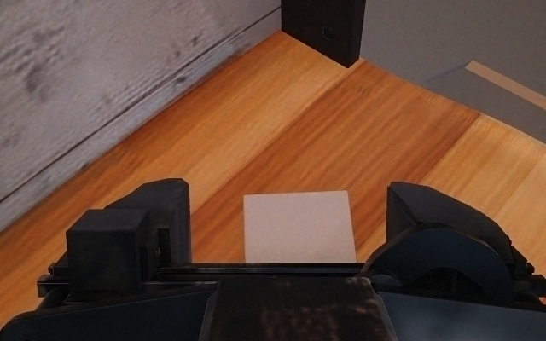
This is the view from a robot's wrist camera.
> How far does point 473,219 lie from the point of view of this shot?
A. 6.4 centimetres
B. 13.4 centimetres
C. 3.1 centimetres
B
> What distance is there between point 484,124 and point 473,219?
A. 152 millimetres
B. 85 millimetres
A
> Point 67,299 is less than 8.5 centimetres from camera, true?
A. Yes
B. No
B
